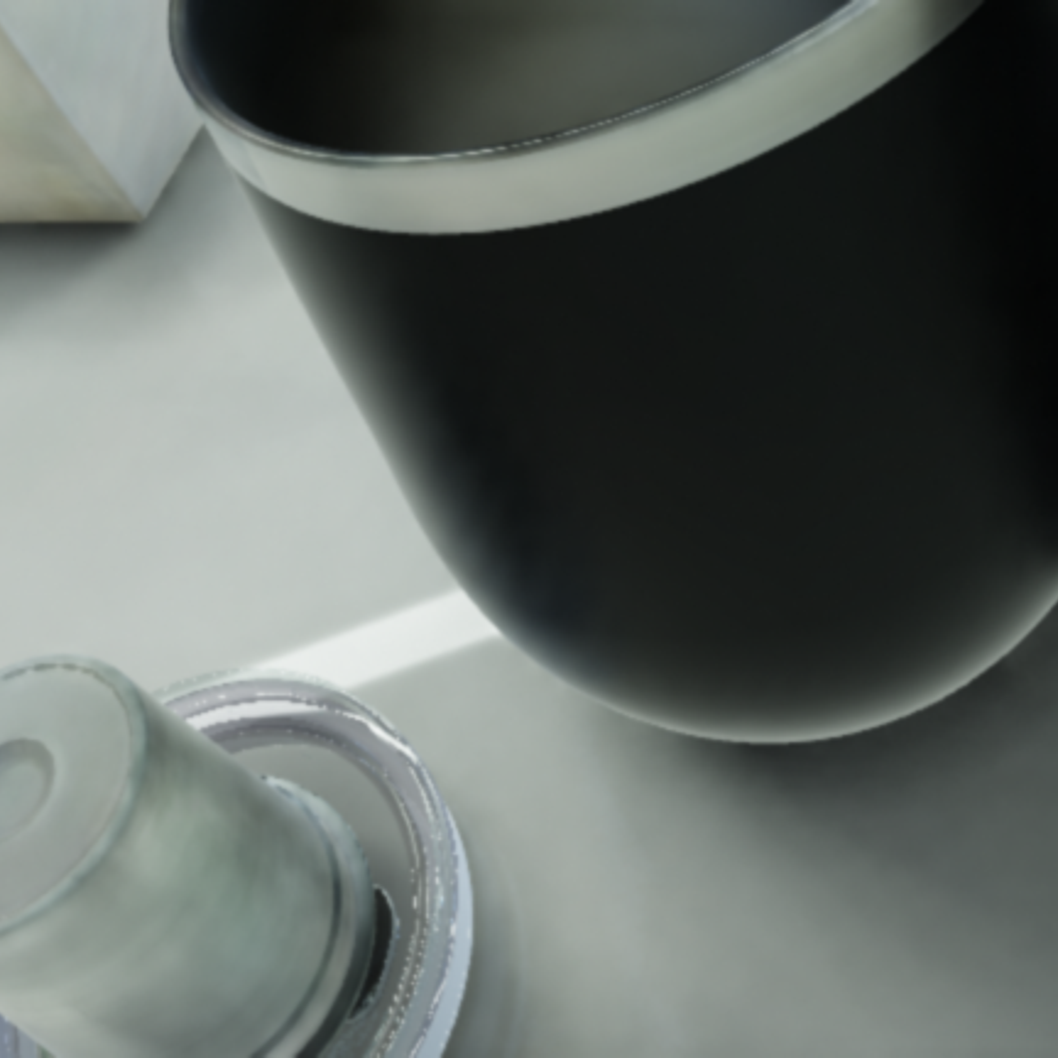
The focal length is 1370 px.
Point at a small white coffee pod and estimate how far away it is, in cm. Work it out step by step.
Pixel: (123, 860)
Opposite edges: (29, 1036), (215, 743)
Apparent size = sqrt((215 - 29)^2 + (1036 - 743)^2) = 347 px
True size ≈ 4.0 cm
Distance = focal length * true size / apparent size = 1370 * 4.0 / 347 = 15.8 cm
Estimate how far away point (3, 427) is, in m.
0.293
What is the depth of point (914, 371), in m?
0.114
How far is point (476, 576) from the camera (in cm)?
15.2
